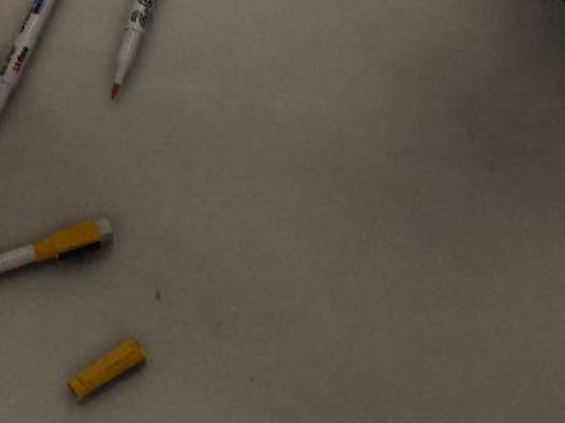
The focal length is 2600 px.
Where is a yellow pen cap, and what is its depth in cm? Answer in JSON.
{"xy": [107, 365], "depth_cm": 132.6}
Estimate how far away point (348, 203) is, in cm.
137.2
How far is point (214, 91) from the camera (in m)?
1.398
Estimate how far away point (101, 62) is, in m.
1.405
